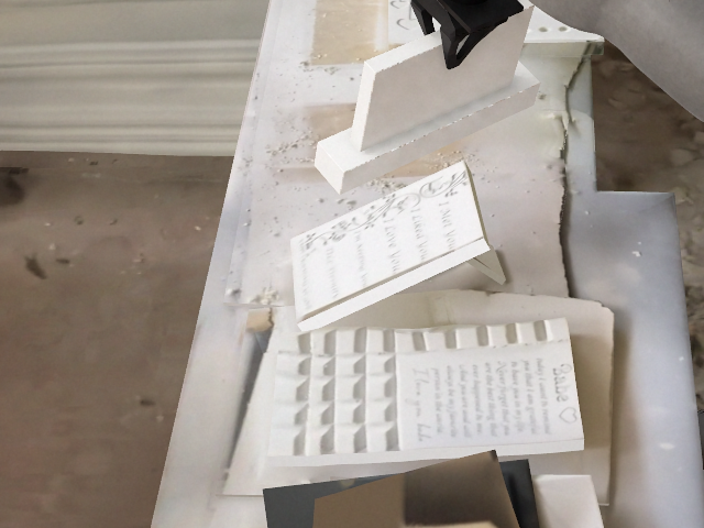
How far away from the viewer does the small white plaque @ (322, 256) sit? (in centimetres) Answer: About 150 centimetres.
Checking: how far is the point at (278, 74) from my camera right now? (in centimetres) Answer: About 179 centimetres.
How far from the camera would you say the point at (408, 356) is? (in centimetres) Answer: About 142 centimetres.
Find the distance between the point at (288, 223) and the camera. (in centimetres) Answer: About 159 centimetres.
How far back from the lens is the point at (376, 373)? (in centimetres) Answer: About 141 centimetres.
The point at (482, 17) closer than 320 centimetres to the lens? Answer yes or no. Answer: Yes.
